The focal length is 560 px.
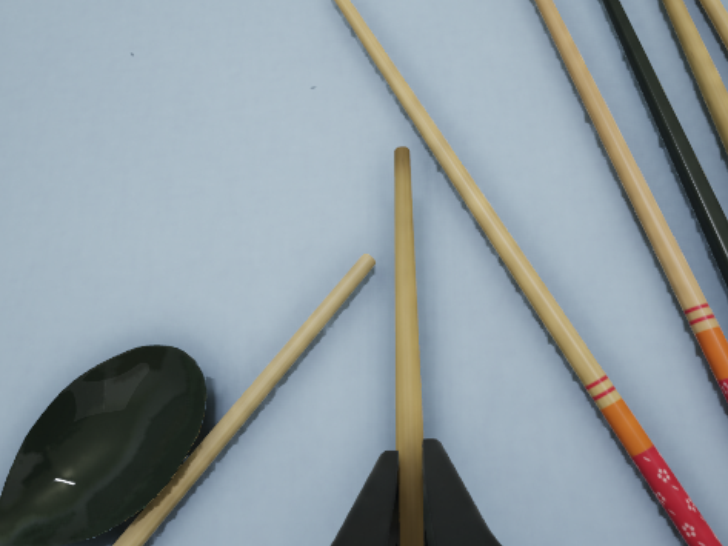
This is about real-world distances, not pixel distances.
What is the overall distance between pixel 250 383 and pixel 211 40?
11.1 cm

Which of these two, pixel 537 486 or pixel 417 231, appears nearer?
pixel 537 486

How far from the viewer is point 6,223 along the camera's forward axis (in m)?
0.164

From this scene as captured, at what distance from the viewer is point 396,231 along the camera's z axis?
12.9 cm

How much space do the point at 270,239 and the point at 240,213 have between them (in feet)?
0.040

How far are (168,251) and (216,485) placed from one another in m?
0.062

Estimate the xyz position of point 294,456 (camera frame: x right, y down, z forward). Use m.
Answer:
(-0.016, 0.043, 0.135)

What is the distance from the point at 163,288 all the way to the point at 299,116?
6.3 centimetres

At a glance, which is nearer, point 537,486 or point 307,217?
point 537,486

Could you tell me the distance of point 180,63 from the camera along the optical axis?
177mm

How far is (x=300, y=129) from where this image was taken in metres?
0.165

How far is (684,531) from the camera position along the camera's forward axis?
0.118m

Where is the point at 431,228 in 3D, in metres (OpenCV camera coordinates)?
(0.019, -0.012, 0.150)

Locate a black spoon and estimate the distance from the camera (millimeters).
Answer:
[70,489], 134 millimeters

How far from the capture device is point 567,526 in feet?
0.409

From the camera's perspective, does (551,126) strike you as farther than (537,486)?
Yes

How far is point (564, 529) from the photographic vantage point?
12.4 centimetres

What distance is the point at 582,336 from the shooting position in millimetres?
137
